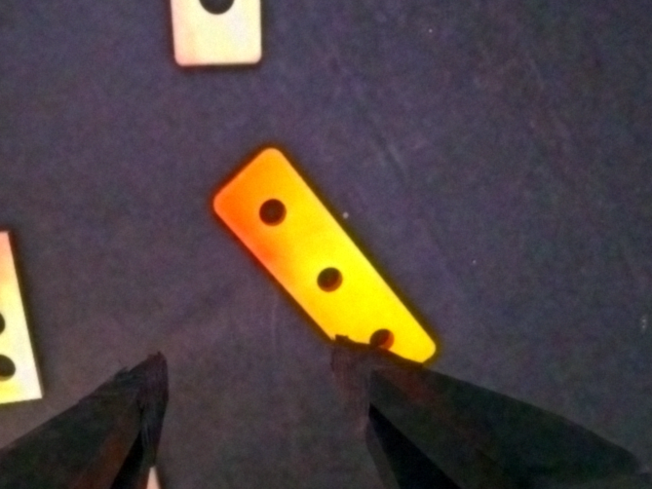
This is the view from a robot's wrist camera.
Verify: pixel (381,433) has smaller depth from the camera than the short wooden board at (19,330). (yes/no) Yes
Verify: pixel (398,472) has smaller depth from the camera than the yellow-orange board at (364,302). (yes/no) Yes
Pixel (412,303) — depth? 21.4 centimetres
Estimate the distance that separates the short wooden board at (19,330) and the yellow-orange board at (364,302). 13.7 centimetres
What distance is pixel (469,16) from the camera at? 19.1 centimetres
How much is the distance from pixel (381,433) to pixel (359,256)? 8.7 centimetres
How far from the camera would you say pixel (378,220) is? 20.1 centimetres
Where along the depth axis is pixel (489,191), counting from the camera? 21.0 centimetres
